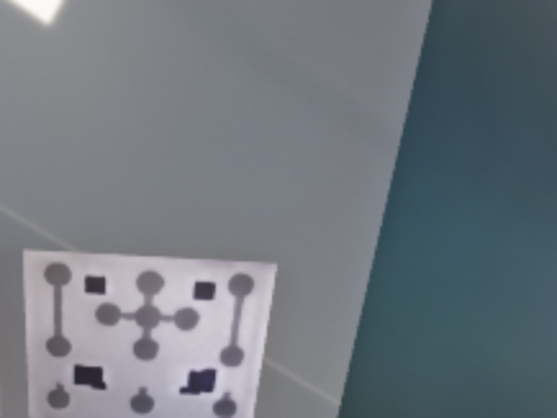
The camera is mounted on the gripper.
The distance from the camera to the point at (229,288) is 10 centimeters.
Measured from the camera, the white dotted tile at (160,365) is 11 centimeters away.
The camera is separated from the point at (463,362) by 12 centimeters.
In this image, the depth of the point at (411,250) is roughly 11 centimeters.
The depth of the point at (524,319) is 12 centimeters.
